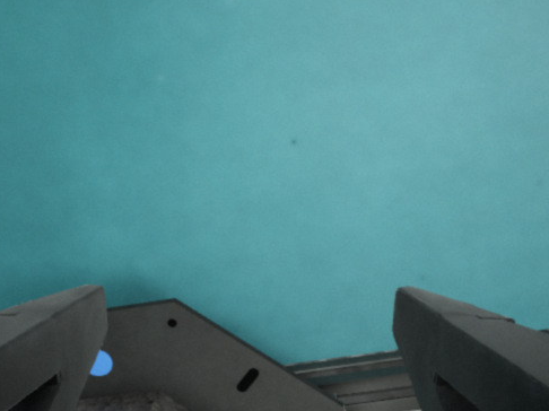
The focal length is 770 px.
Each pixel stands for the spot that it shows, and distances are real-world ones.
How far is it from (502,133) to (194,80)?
0.128m

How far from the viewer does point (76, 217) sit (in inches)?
13.35

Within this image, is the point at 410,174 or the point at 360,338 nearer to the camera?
the point at 410,174

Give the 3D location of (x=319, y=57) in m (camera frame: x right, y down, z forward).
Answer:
(0.018, -0.060, 0.311)

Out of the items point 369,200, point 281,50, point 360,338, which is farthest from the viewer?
point 360,338

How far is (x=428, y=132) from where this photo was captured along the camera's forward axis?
320 mm

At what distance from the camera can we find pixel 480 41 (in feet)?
1.005

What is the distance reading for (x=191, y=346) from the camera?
0.316 m

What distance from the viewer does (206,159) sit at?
328mm

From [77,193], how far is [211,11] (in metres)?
0.098

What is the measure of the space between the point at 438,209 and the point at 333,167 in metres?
0.049

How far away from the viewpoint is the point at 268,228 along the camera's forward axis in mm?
338

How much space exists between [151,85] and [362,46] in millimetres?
87

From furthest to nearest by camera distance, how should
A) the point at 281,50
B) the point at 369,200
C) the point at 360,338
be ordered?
the point at 360,338 → the point at 369,200 → the point at 281,50

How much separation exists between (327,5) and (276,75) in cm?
3.4

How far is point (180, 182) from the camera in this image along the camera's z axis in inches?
13.05

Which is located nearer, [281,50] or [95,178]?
[281,50]

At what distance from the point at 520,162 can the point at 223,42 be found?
132 millimetres

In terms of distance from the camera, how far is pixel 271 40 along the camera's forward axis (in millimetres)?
309

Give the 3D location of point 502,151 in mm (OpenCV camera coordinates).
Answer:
(94, -22, 322)

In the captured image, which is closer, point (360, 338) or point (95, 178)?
point (95, 178)

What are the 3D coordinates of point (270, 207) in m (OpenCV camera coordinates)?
(-0.002, 0.001, 0.334)

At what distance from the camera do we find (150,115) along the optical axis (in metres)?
0.322
